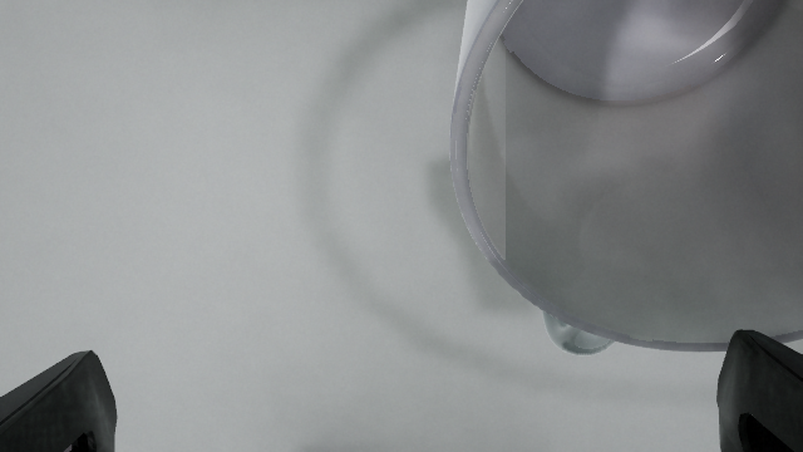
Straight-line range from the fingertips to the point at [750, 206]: eight centimetres.
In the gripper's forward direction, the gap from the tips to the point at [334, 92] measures twelve centimetres.
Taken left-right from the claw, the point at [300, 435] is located five centimetres to the left.
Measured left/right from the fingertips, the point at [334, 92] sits two centimetres to the left.
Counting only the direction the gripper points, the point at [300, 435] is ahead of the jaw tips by fourteen centimetres.
